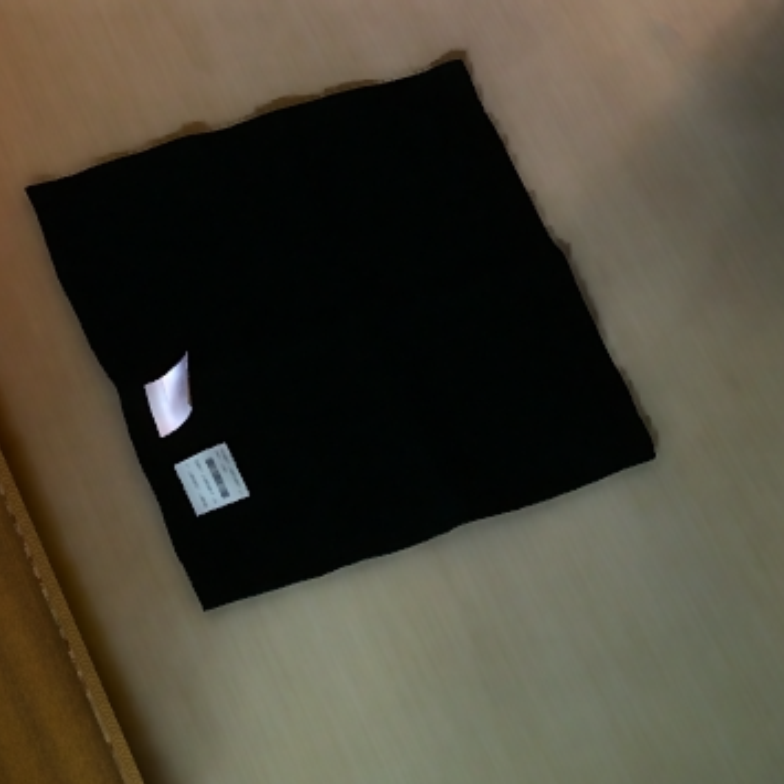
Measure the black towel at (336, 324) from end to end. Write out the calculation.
Actual size: about 30.7 cm
Endpoints: (121, 405), (553, 243)
Size in pixels = sqrt((553 - 121)^2 + (405 - 243)^2) = 461 px
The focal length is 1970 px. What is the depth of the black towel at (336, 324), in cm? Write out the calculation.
Depth = focal length * actual size / size in pixels = 1970 * 30.7 / 461 = 131.2 cm
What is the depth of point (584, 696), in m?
1.181
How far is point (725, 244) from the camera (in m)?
1.294
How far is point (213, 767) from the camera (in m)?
1.154
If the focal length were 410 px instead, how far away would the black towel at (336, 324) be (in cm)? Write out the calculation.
Depth = focal length * actual size / size in pixels = 410 * 30.7 / 461 = 27.3 cm
